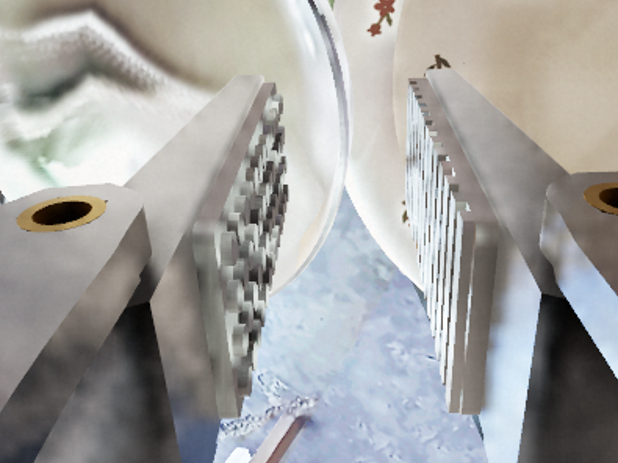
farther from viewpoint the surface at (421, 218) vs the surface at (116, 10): The surface at (116, 10)
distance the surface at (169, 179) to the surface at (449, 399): 1.4 in
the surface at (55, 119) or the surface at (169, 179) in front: The surface at (169, 179)
